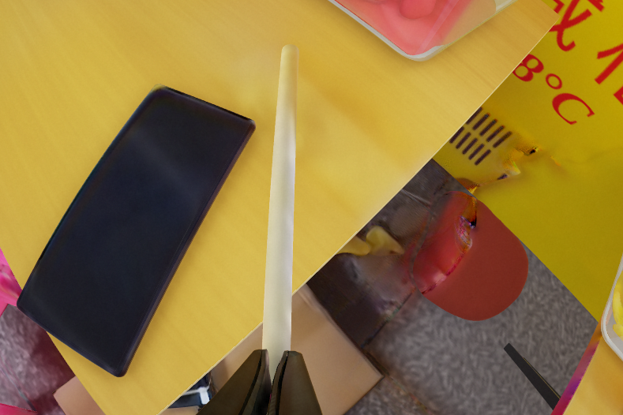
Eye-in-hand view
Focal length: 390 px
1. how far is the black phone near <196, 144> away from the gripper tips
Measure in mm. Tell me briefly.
157 mm in a straight line.
